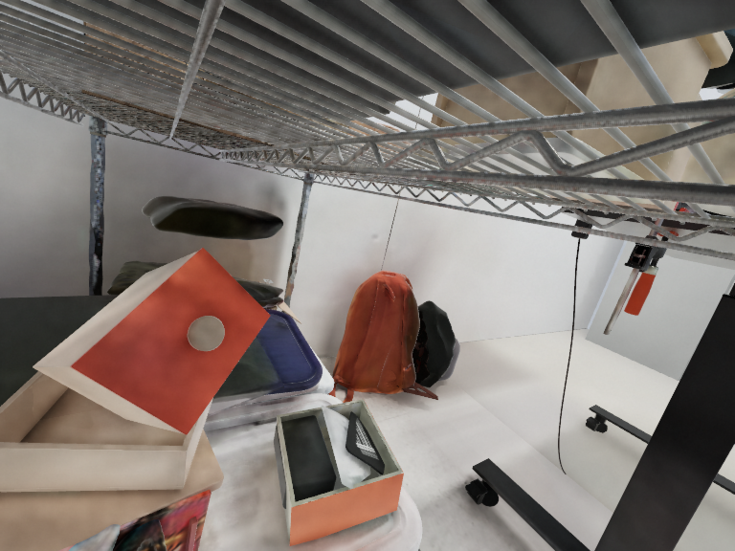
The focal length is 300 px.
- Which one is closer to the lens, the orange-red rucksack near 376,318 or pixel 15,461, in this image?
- I'd say pixel 15,461.
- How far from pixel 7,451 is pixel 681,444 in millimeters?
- Roughly 846 mm in a straight line.
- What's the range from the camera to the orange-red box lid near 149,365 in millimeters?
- Roughly 213 mm.
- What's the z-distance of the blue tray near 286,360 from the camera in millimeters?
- The camera is 558 mm from the blue tray near 286,360.
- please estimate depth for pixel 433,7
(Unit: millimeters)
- Roughly 80 mm.
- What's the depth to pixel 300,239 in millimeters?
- Roughly 981 mm from the viewpoint.
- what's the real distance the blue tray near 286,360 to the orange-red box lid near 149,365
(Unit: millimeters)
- approx 357 mm
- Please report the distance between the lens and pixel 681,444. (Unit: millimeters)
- Close to 505 mm.
